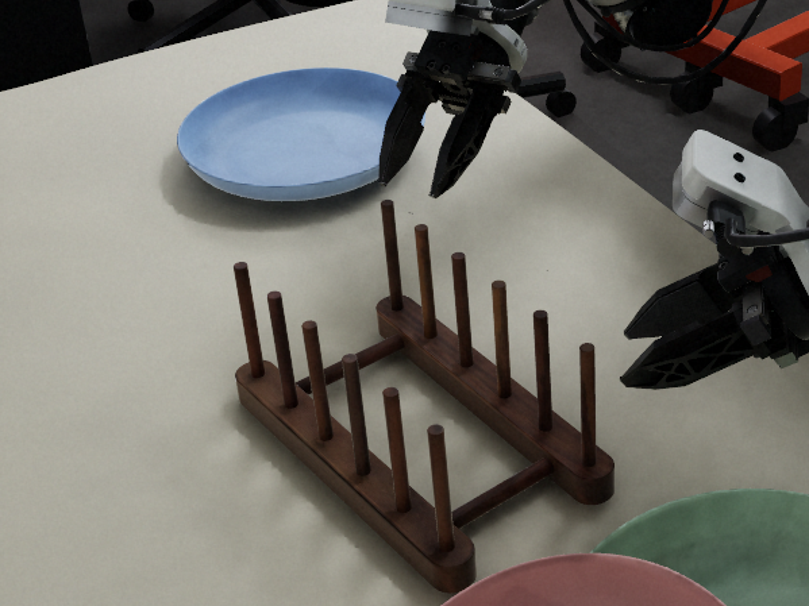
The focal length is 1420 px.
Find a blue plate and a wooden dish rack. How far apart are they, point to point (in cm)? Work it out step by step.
Blue plate: pixel (307, 149), depth ~ 111.0 cm
Wooden dish rack: pixel (390, 510), depth ~ 74.5 cm
Offset across the image ~ 21.9 cm
Depth offset = 111.0 - 74.5 = 36.5 cm
Total distance = sqrt(offset across the image**2 + depth offset**2) = sqrt(21.9**2 + 36.5**2) = 42.6 cm
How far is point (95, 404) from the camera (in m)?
0.859
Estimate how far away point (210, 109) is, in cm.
113.9
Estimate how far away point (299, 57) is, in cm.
126.5
